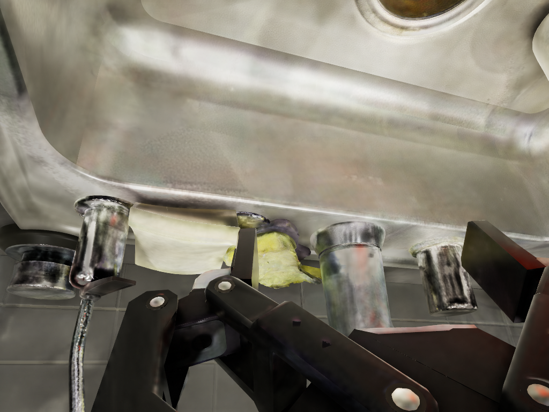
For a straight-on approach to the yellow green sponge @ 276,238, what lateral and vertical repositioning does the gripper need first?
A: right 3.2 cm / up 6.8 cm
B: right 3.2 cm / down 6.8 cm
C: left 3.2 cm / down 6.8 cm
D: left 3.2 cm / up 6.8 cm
C
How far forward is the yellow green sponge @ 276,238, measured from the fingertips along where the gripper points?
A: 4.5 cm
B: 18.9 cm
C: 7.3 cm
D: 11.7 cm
D
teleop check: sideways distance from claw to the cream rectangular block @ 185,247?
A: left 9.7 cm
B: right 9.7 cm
A
